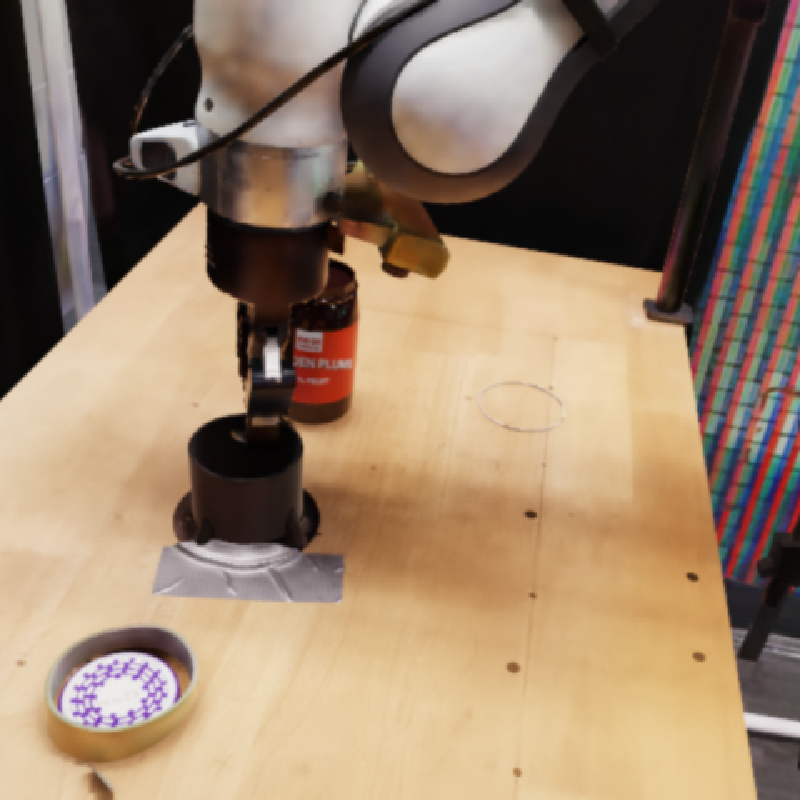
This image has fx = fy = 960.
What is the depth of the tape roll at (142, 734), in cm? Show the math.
True size ≈ 8.1 cm
Opposite edges: (45, 693), (196, 693)
Size in pixels = 196 - 45 = 151 px
Depth = focal length · true size / size in pixels = 960 · 8.1 / 151 = 51.5 cm
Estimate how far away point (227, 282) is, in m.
0.575
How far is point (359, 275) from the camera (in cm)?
107.0
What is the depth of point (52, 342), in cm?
135.4
